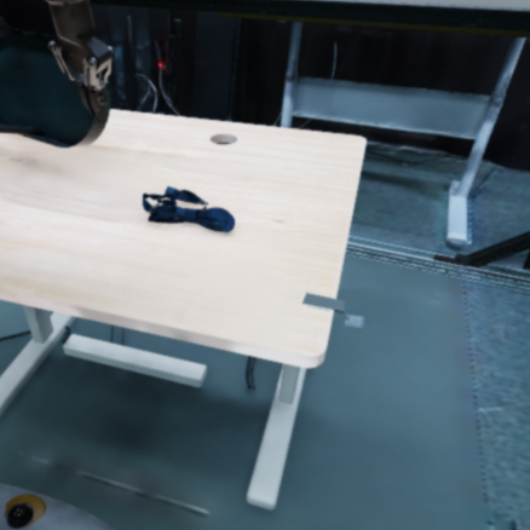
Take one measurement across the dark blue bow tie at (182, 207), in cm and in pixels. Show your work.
Real span ≈ 12.7 cm
Endpoints: (142, 201), (232, 215)
Span in pixels = √((232 − 142)² + (215 − 201)²) = 91 px
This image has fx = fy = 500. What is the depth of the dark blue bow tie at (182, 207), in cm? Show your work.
Distance = focal length × real span ÷ span in pixels = 500 × 12.7 ÷ 91 = 69.8 cm
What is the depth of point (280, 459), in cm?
109.1
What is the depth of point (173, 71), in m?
2.317
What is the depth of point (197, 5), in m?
1.463
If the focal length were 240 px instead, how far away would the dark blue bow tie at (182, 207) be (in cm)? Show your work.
Distance = focal length × real span ÷ span in pixels = 240 × 12.7 ÷ 91 = 33.5 cm
